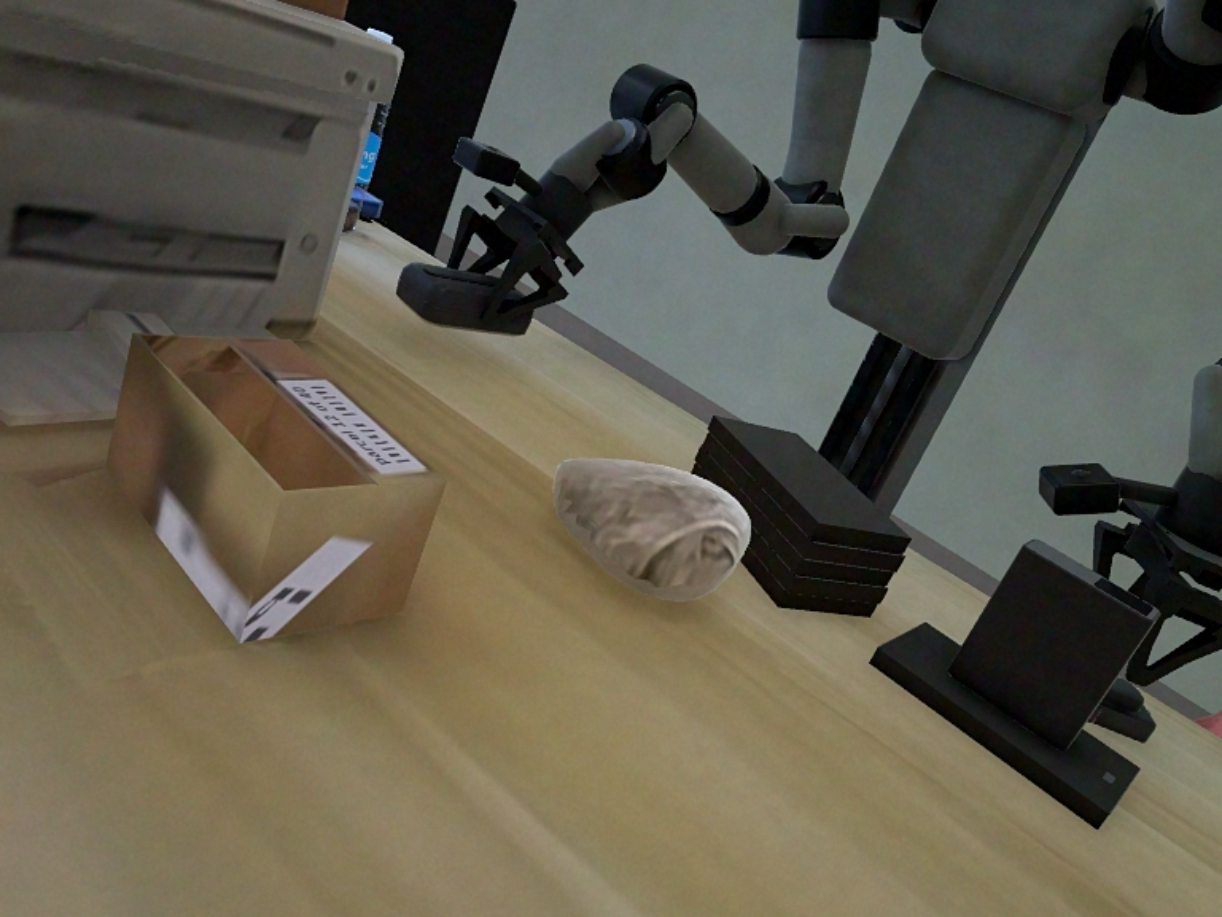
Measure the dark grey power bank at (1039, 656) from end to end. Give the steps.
Physical size ≈ 10.8 cm
Edge pixels: (1002, 713), (1095, 573)
Size in the image = √((1095 − 1002)² + (713 − 573)²) = 168 px
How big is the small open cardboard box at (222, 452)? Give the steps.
Physical size ≈ 19.1 cm
Edge pixels: (125, 365), (399, 611)
Size in the image = √((399 − 125)² + (611 − 365)²) = 368 px
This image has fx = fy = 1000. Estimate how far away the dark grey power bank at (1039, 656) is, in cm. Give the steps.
Depth = focal length × physical size ÷ size in the image = 1000 × 10.8 ÷ 168 = 64.3 cm
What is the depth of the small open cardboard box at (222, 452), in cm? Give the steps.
Depth = focal length × physical size ÷ size in the image = 1000 × 19.1 ÷ 368 = 51.9 cm
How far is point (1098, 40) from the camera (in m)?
0.96
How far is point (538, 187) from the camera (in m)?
0.90
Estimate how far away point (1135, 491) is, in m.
0.68
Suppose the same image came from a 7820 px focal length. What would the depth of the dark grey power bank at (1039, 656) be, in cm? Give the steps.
Depth = focal length × physical size ÷ size in the image = 7820 × 10.8 ÷ 168 = 502.7 cm
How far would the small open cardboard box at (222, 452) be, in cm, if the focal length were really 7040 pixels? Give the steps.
Depth = focal length × physical size ÷ size in the image = 7040 × 19.1 ÷ 368 = 365.4 cm
